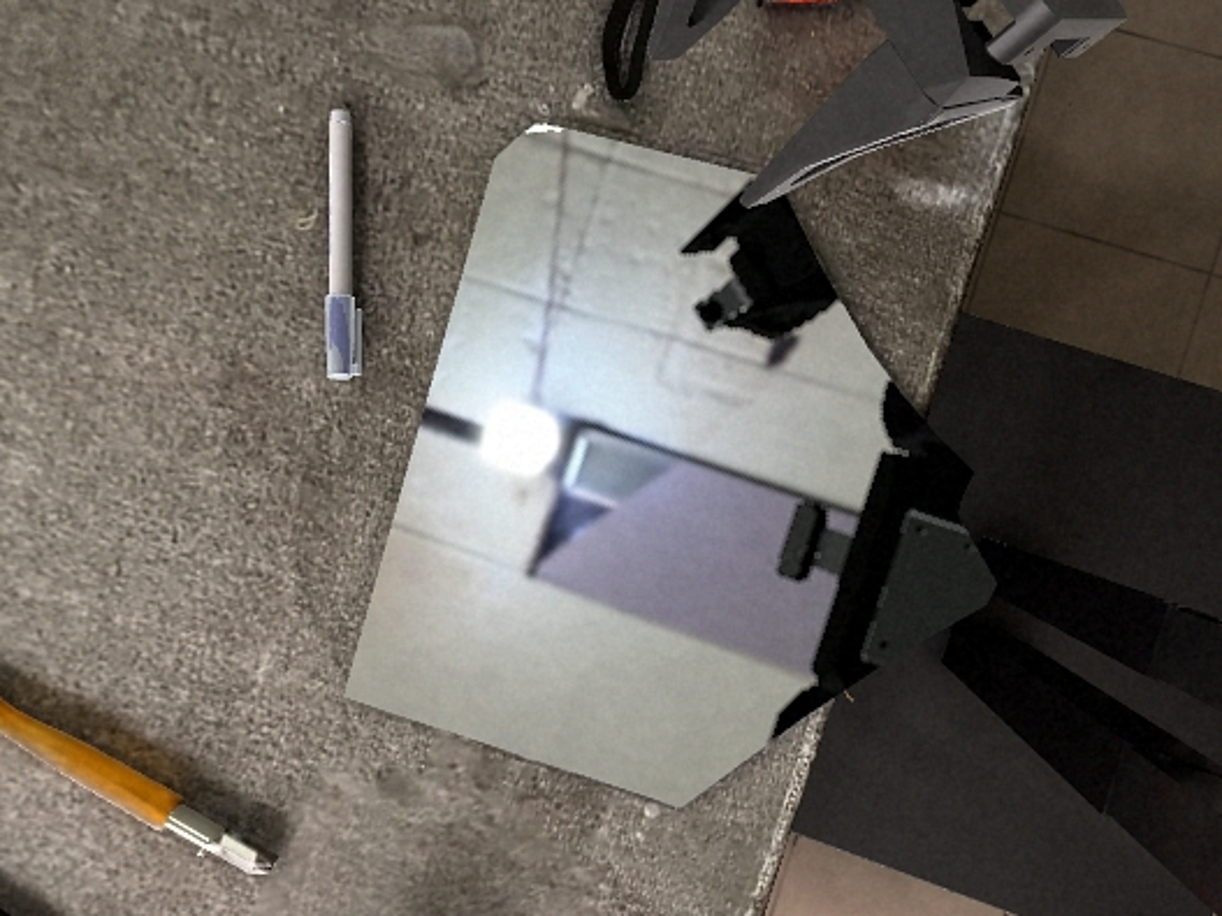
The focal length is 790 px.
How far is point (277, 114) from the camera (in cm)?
40.8
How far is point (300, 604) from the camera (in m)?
0.396
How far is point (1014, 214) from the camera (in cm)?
112.1
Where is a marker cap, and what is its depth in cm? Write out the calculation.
Location: (339, 325)
Endpoints: (343, 295), (343, 377)
Size in the image = 377 - 295 = 82 px
Physical size ≈ 4.1 cm
Distance from the camera = focal length × physical size / size in the image = 790 × 4.1 / 82 = 39.5 cm
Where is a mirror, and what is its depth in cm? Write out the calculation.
Location: (743, 478)
Endpoints: (627, 790), (791, 206)
Size in the image = √((791 - 627)² + (790 - 206)²) = 607 px
Physical size ≈ 29.2 cm
Distance from the camera = focal length × physical size / size in the image = 790 × 29.2 / 607 = 38.0 cm
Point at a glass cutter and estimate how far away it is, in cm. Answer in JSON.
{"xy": [3, 717], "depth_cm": 39.4}
